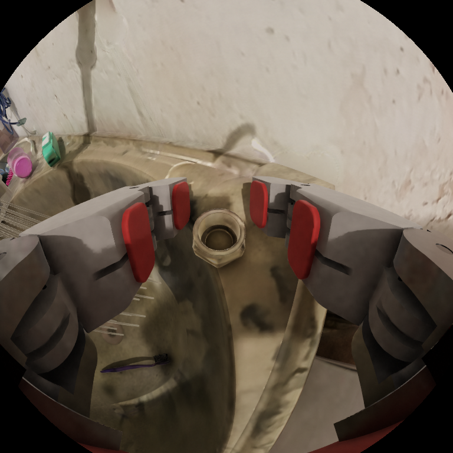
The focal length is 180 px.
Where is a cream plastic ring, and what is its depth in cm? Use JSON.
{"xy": [202, 230], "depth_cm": 14.4}
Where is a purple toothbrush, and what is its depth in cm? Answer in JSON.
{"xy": [158, 359], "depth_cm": 24.6}
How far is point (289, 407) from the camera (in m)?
0.08
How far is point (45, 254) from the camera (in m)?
0.03
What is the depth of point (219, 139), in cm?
17.8
